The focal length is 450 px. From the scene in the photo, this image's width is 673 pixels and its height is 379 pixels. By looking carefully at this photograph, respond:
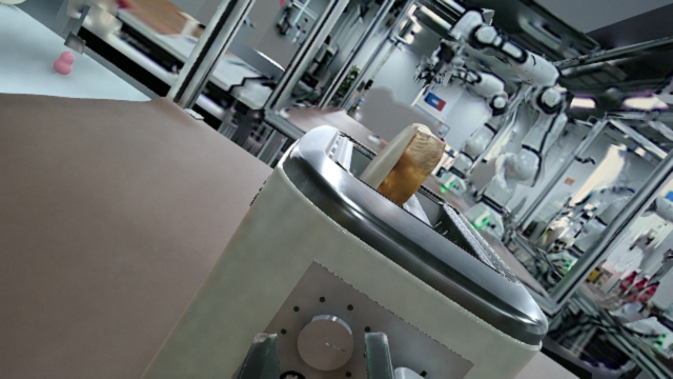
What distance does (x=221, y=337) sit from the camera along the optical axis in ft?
0.650

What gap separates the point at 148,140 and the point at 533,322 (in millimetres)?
567

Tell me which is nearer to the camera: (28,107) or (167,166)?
(28,107)

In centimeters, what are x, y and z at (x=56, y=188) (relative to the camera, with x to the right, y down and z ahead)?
(-24.6, 0.0, 39.5)

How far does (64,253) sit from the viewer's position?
1.086 feet

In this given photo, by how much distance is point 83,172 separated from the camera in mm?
447

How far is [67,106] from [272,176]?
467mm

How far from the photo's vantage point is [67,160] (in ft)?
1.471

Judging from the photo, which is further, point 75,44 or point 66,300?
point 75,44

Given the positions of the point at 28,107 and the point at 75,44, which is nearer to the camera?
the point at 28,107

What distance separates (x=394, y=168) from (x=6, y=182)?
1.037 feet

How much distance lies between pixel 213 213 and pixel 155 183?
0.075m

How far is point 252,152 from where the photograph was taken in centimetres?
160.9

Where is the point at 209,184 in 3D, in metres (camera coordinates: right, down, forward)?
(-0.174, -0.006, 0.618)

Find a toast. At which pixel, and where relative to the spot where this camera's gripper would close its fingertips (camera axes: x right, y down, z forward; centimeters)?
(410,166), offset (4.6, -7.4, 9.9)

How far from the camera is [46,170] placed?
0.411 metres

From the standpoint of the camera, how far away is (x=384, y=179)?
0.258m

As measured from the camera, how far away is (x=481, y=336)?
184 mm
